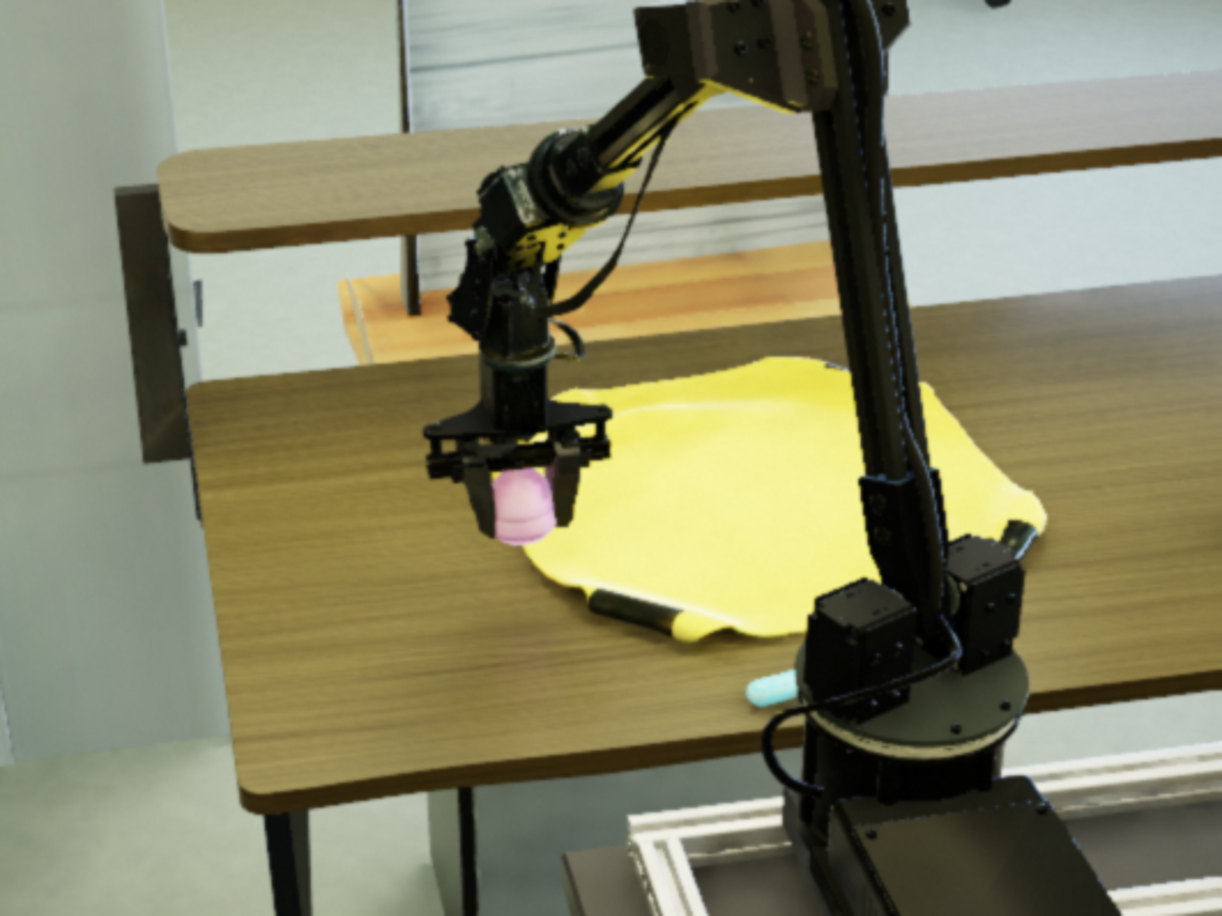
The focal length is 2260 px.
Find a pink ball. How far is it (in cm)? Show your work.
Pixel: (528, 502)
Endpoints: (495, 507), (552, 505)
Span in pixels = √((552 - 495)² + (507 - 505)²) = 57 px
Actual span ≈ 3.1 cm
Distance from the camera = focal length × actual span / span in pixels = 2260 × 3.1 / 57 = 122.9 cm
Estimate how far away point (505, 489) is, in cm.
121.4
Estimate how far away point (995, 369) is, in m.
1.47
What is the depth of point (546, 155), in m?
1.07
